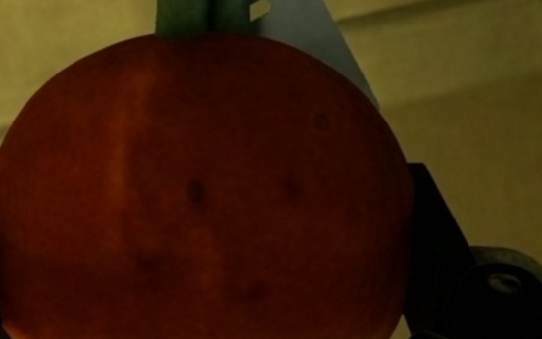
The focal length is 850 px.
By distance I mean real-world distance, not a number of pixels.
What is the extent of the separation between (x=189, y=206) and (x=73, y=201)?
0.019m

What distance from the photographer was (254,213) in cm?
13.1

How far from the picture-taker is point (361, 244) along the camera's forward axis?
0.460 feet

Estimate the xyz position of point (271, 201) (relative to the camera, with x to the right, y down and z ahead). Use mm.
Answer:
(0, 5, 131)

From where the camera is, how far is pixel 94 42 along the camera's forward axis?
0.267 m

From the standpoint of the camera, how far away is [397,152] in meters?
0.153

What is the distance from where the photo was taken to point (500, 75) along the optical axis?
11.24 inches

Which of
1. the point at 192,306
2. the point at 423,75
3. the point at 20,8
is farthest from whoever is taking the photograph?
the point at 423,75

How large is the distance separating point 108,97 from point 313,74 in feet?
0.112

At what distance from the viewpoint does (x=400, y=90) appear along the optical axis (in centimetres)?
28.5

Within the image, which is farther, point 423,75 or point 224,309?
point 423,75

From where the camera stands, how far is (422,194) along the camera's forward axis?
0.158m

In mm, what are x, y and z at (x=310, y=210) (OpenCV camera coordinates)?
(6, 6, 134)

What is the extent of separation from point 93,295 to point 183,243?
17mm

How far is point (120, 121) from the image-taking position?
0.133 meters

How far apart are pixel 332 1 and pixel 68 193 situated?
15.6 centimetres

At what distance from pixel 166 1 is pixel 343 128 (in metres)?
0.038

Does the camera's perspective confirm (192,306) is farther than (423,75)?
No

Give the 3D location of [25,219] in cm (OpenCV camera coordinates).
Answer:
(-4.0, 0.8, 13.7)

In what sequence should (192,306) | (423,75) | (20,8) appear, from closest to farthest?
(192,306)
(20,8)
(423,75)

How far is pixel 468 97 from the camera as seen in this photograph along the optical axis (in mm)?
289
